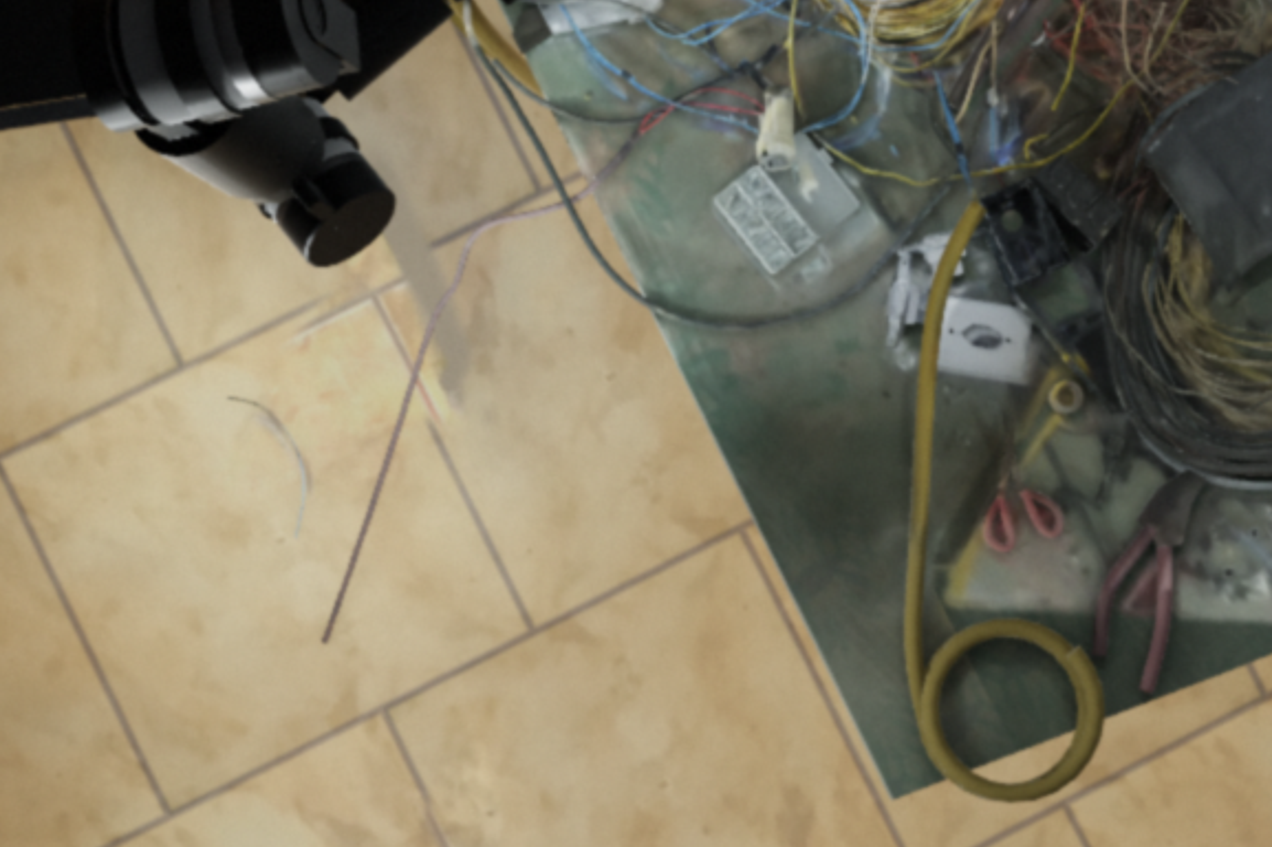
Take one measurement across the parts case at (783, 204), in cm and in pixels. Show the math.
Actual size ≈ 12.1 cm
Edge pixels: (741, 237), (831, 167)
Apparent size = √((831 − 741)² + (237 − 167)²) = 114 px
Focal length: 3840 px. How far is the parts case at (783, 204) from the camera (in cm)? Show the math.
Distance from the camera = focal length × actual size ÷ apparent size = 3840 × 12.1 ÷ 114 = 407.6 cm
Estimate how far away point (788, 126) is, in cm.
400.0
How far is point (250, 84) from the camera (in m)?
3.033
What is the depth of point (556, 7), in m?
4.030
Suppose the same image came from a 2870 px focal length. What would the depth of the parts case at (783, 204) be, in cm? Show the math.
Distance from the camera = focal length × actual size ÷ apparent size = 2870 × 12.1 ÷ 114 = 304.6 cm
